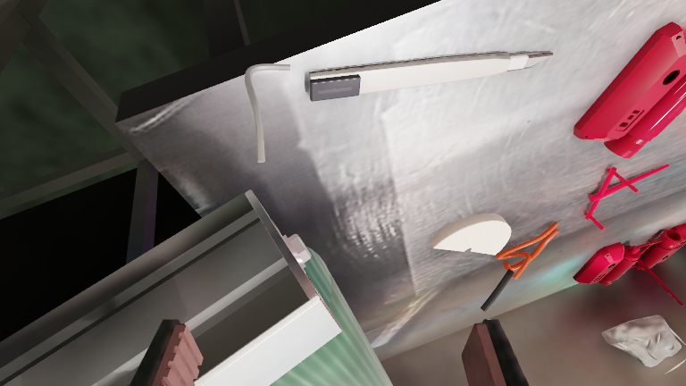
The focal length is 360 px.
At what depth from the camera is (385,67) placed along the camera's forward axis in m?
0.200

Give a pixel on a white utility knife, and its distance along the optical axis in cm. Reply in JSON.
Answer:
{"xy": [447, 72], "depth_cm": 21.3}

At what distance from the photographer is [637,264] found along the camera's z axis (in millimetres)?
590

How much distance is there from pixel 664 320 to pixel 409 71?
61.6 centimetres

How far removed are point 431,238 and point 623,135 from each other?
17.9 cm

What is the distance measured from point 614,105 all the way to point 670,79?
0.120ft

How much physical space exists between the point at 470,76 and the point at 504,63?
0.022 m

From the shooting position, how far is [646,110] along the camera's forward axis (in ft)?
0.902

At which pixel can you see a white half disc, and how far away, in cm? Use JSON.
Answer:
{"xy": [490, 234], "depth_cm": 37.1}

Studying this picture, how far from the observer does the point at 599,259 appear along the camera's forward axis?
53.3 cm

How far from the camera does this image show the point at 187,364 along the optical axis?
0.338 ft

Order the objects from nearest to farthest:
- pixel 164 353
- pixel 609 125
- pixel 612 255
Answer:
pixel 164 353, pixel 609 125, pixel 612 255

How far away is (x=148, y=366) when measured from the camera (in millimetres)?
92

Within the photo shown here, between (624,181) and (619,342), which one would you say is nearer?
(624,181)

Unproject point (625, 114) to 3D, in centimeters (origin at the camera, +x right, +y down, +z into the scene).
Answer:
(21.2, -5.9, 27.1)

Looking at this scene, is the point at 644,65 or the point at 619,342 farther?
the point at 619,342

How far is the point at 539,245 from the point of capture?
437mm

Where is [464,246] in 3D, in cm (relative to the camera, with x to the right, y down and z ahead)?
(12.5, 5.5, 37.3)

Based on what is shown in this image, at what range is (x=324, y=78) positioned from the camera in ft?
0.630

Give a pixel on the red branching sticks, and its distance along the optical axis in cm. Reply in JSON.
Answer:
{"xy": [595, 199], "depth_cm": 38.7}

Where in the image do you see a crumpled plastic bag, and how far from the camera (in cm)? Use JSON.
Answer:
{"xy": [656, 339], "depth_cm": 53.8}
